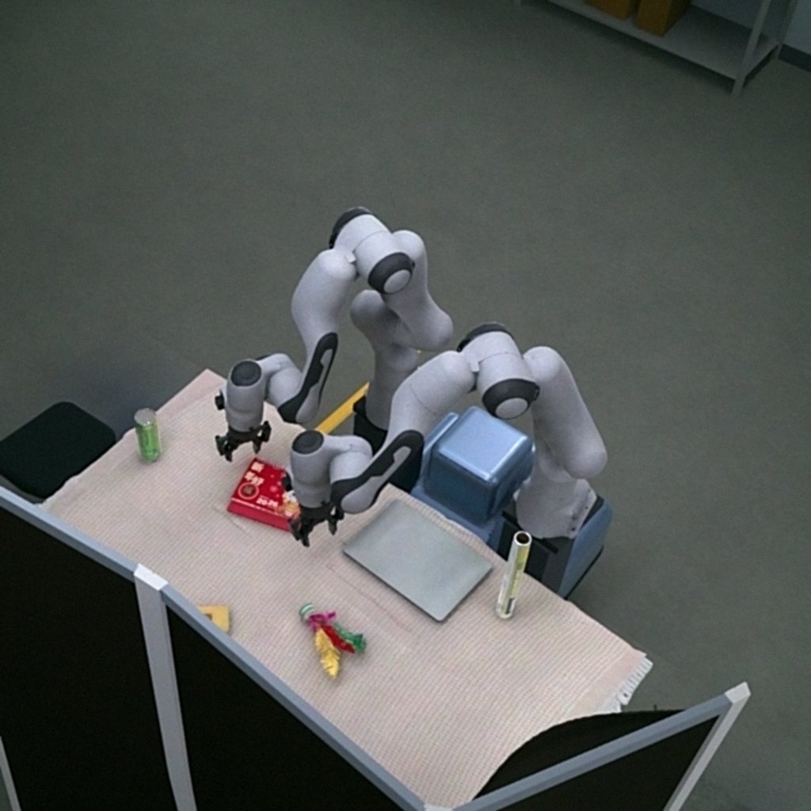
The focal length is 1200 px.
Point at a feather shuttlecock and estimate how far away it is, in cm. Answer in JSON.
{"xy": [310, 614], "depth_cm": 271.6}
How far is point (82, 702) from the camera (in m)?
2.10
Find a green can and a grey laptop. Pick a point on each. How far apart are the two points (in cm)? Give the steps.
Green can: pixel (150, 435), depth ≈ 293.4 cm
Grey laptop: pixel (423, 565), depth ≈ 285.3 cm
Offset in the image plane ≈ 73.5 cm
Depth offset = 293.4 - 285.3 = 8.1 cm
Straight-line distance = √(offset in the image plane² + depth offset²) = √(73.5² + 8.1²) = 73.9 cm
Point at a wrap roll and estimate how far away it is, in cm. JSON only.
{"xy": [508, 592], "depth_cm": 270.6}
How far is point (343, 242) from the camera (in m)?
2.60
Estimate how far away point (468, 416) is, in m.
3.15
